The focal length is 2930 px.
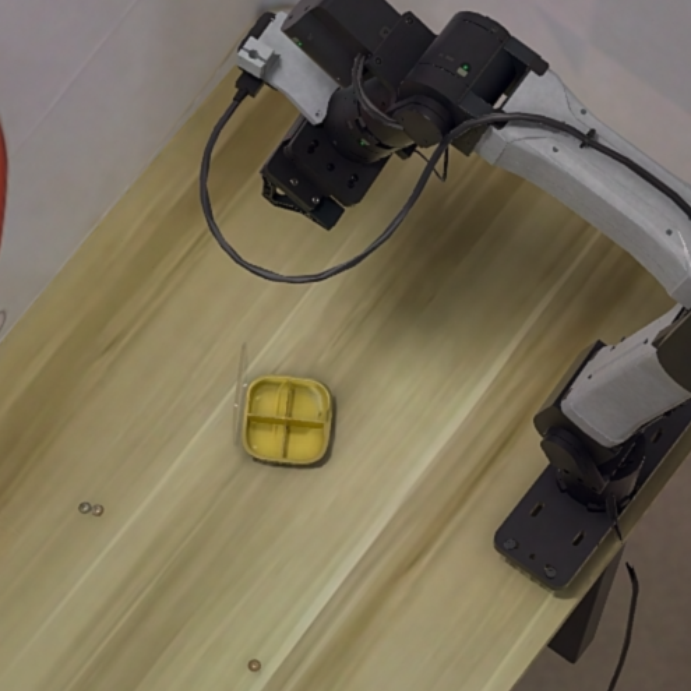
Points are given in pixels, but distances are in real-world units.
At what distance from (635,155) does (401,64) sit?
170 millimetres

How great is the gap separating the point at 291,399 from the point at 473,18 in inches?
20.94

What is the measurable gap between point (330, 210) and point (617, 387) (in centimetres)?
24.5

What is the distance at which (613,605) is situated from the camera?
10.162ft

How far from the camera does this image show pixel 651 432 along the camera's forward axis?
2.339 meters

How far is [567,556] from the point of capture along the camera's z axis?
2.293 metres

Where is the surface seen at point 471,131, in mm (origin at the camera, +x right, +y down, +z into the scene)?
(82, -140, 1918)

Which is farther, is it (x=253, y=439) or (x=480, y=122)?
(x=253, y=439)

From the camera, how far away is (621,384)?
210.4 centimetres

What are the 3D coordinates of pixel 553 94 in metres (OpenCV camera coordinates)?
(0.136, -0.164, 1.914)

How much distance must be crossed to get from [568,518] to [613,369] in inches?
9.28

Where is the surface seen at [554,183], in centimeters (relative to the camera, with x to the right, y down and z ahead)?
(13.8, -10.6, 192.5)

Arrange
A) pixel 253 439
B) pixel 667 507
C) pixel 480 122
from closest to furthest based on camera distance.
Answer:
pixel 480 122, pixel 253 439, pixel 667 507

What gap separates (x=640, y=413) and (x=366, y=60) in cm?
35.8

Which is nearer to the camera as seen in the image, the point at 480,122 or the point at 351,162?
the point at 480,122

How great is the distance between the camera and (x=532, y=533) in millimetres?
2300

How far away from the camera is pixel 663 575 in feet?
10.212

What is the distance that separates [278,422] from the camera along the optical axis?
7.733ft

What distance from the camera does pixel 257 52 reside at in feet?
6.651

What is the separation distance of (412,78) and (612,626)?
4.230 feet

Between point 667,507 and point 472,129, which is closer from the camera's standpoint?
point 472,129

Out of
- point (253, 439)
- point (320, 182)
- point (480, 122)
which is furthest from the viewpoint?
point (253, 439)

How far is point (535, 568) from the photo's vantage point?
7.506 feet
